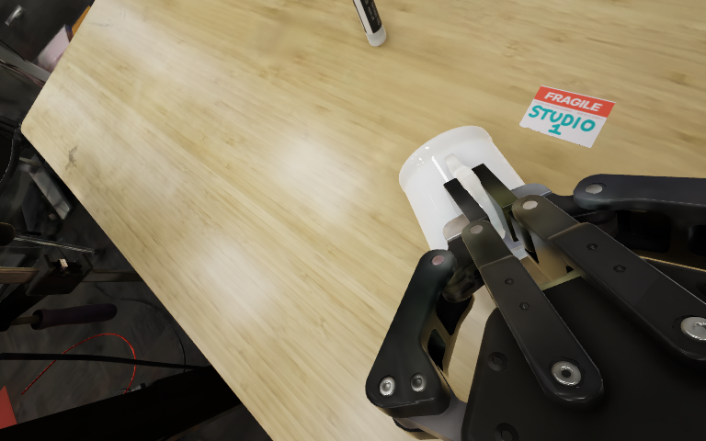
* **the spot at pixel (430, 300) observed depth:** 102 millimetres.
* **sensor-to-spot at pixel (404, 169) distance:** 199 millimetres.
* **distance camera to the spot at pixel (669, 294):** 65 millimetres.
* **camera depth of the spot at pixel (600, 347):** 70 millimetres.
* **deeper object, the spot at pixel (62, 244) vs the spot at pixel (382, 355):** The spot at pixel (62, 244).
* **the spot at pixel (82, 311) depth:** 388 millimetres.
